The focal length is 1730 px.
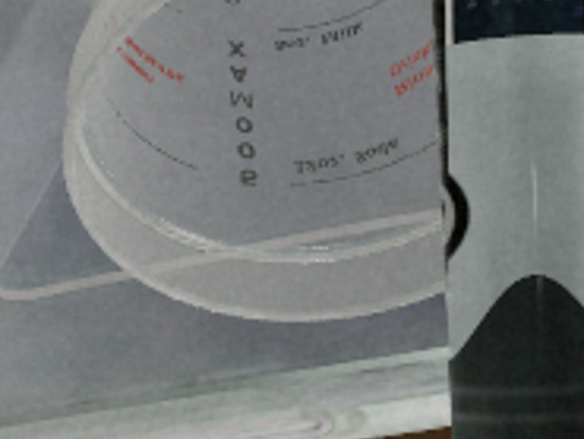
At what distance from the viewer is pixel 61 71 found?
426 mm

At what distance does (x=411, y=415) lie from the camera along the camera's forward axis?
526 mm

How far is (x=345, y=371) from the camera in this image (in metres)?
0.516

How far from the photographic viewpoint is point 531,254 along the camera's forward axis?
158 millimetres

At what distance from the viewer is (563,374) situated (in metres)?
0.158

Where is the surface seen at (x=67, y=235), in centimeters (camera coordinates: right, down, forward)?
(-6.1, 0.4, 46.9)

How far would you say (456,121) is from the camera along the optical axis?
16.2 cm

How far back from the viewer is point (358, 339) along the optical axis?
0.511 meters

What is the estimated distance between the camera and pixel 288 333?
507 millimetres

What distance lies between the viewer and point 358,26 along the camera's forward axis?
1.209ft
